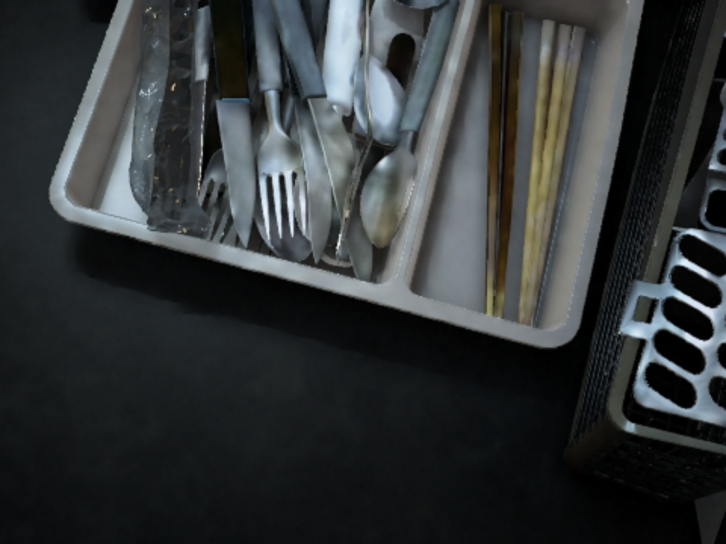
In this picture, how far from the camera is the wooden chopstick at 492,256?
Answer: Roughly 63.5 centimetres from the viewpoint.
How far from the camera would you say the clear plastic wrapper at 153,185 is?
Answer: That's 59.3 centimetres.
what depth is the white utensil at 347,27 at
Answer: 65.0 centimetres.
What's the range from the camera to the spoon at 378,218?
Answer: Approximately 61.5 centimetres.
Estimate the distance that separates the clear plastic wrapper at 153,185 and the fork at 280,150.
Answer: approx 7.4 centimetres
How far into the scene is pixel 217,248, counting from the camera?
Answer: 58.3 centimetres from the camera.
